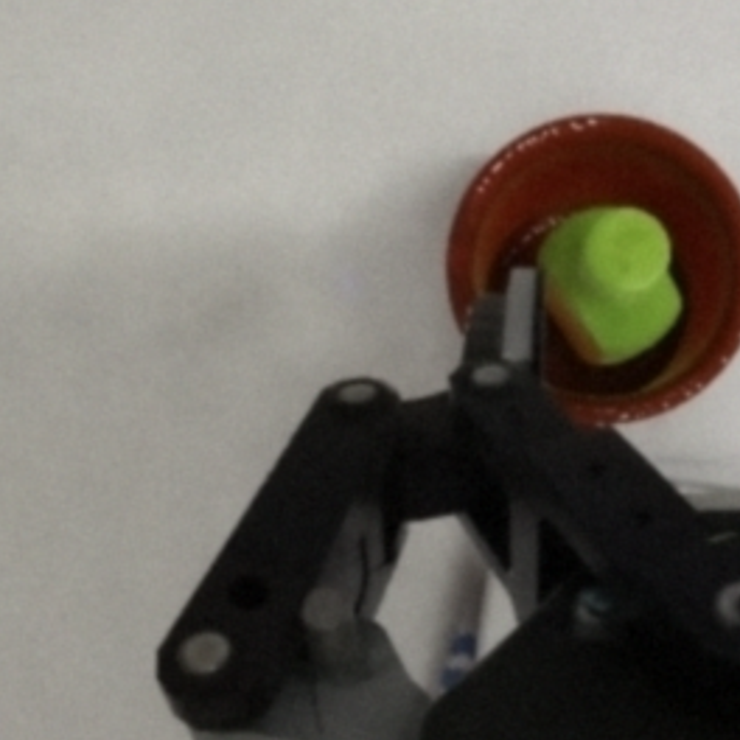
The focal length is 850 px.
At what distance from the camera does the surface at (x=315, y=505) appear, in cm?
~9.9 centimeters
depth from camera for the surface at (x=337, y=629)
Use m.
~0.083 meters
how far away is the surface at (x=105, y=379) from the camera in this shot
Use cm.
~34.5 centimeters
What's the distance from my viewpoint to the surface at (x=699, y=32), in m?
~0.311 meters
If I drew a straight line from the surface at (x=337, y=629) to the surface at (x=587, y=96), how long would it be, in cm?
~28.4 centimeters
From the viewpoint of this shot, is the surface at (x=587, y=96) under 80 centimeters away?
Yes
